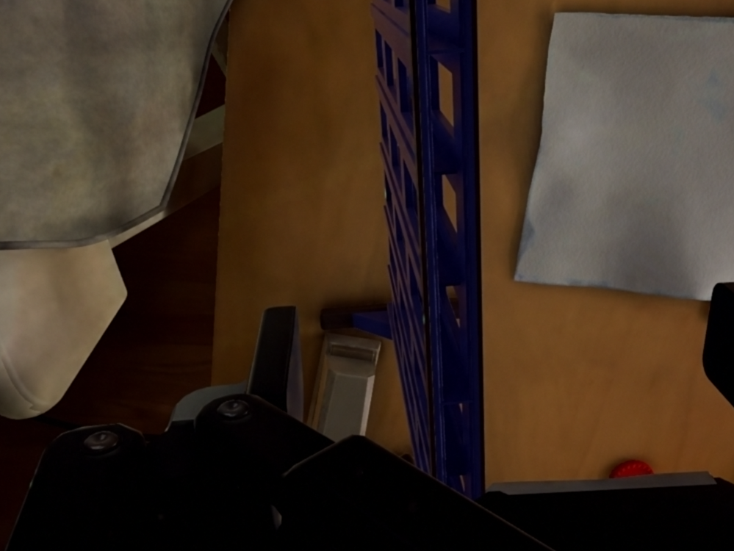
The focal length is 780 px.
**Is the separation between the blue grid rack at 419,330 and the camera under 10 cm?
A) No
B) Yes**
A) No

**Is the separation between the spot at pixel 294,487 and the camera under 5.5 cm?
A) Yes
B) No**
B) No

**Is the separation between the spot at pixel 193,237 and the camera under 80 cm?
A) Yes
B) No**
B) No

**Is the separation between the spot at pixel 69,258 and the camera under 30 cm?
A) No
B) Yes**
A) No

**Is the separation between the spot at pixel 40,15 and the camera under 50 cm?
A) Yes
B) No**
A) Yes

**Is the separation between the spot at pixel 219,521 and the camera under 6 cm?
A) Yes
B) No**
B) No

